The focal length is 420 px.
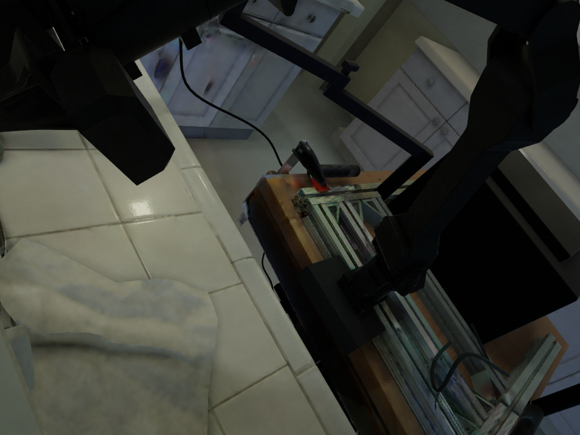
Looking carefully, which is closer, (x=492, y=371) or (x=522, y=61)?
(x=522, y=61)

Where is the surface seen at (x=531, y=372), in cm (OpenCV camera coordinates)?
(48.1, 30.8, 83.1)

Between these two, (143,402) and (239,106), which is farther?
(239,106)

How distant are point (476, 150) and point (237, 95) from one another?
1708mm

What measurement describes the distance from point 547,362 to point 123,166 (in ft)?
3.25

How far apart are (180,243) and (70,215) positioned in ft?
0.40

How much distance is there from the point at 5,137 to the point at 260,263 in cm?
145.8

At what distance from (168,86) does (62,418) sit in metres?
1.59

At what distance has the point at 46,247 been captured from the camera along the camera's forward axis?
40.4 cm

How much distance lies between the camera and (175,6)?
0.22 m

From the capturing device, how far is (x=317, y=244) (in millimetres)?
732

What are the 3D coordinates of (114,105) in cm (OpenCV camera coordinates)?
(-7.3, -4.7, 17.6)

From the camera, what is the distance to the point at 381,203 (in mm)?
894

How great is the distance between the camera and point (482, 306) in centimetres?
84.1

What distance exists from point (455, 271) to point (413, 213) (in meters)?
0.41

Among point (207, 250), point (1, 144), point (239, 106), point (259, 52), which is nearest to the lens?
point (1, 144)

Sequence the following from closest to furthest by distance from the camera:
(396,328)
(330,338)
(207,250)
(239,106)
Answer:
(207,250) < (396,328) < (330,338) < (239,106)

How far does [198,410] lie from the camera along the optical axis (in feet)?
1.27

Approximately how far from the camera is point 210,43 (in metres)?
1.64

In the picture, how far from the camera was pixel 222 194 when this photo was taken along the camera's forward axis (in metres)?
2.01

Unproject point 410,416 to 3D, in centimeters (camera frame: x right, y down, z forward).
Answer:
(18.0, 29.7, 62.5)

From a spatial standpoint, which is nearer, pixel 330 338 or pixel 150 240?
pixel 150 240

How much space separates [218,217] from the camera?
56.4 centimetres
